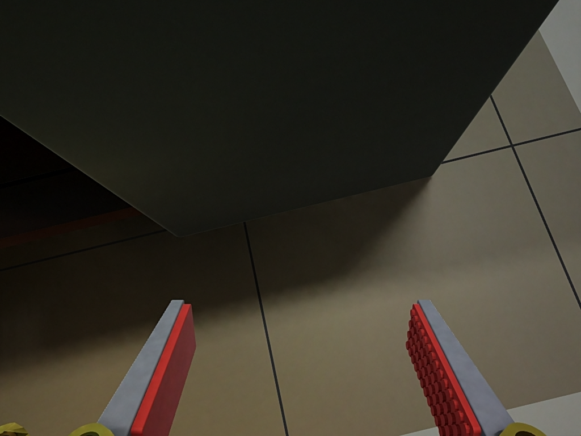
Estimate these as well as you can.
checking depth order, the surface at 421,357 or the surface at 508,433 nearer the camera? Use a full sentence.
Weighing the surface at 421,357 against the surface at 508,433 for camera distance, the nearer is the surface at 508,433.
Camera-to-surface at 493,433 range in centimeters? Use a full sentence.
From the lens, the surface at 493,433 is about 10 centimeters away.
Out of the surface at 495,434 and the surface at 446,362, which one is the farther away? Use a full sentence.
Comparing how far the surface at 495,434 and the surface at 446,362 are from the camera, the farther is the surface at 446,362.
